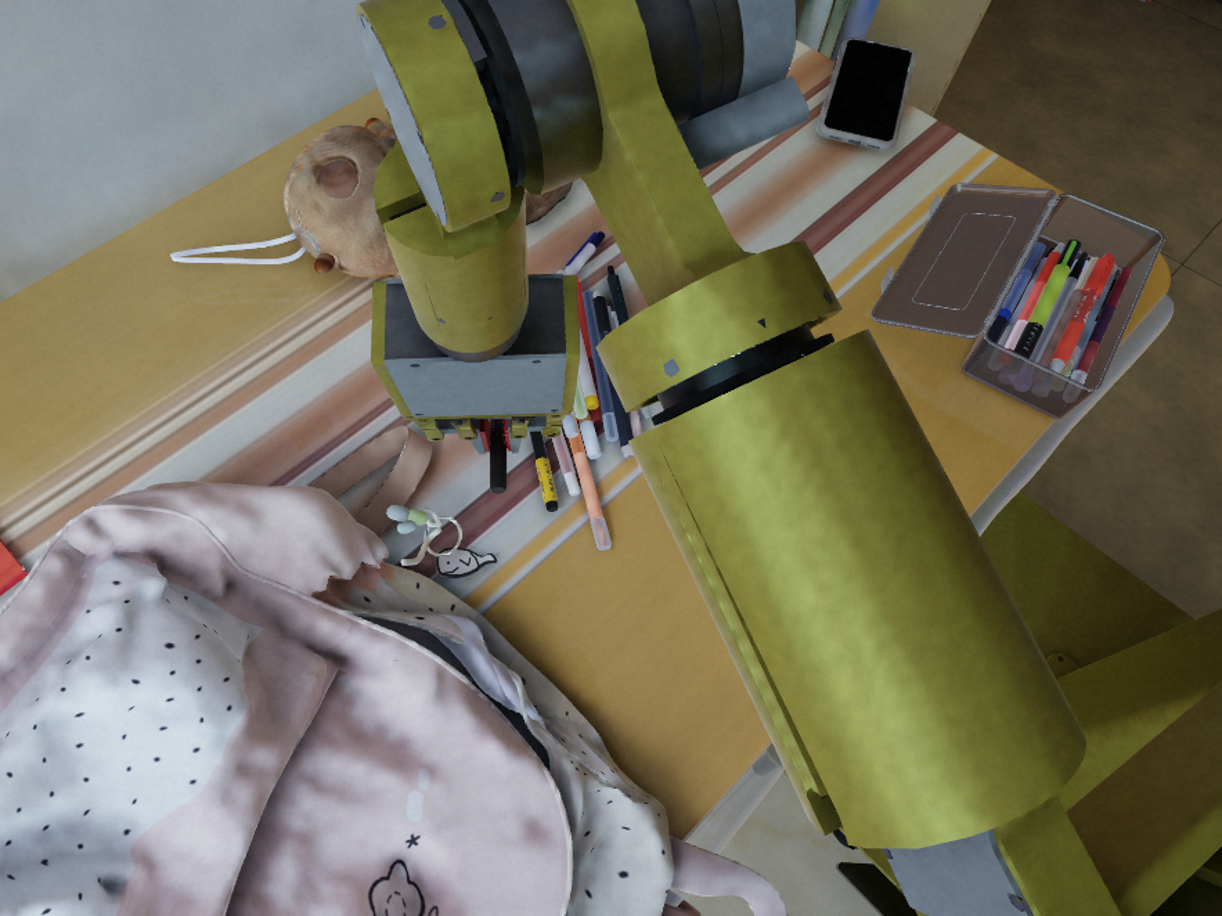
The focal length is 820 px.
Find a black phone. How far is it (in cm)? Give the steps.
Pixel: (867, 93)
Edge pixels: (829, 84), (906, 102)
Span in the image = sqrt((906 - 829)**2 + (102 - 84)**2) = 79 px
Physical span ~ 7.4 cm
Depth = focal length * physical span / span in the image = 820 * 7.4 / 79 = 76.8 cm
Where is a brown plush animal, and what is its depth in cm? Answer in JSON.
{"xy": [343, 172], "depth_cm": 67.2}
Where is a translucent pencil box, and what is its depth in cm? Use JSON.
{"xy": [958, 277], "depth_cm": 66.6}
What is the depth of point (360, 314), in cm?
69.5
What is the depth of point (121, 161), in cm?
80.0
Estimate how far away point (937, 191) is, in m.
0.753
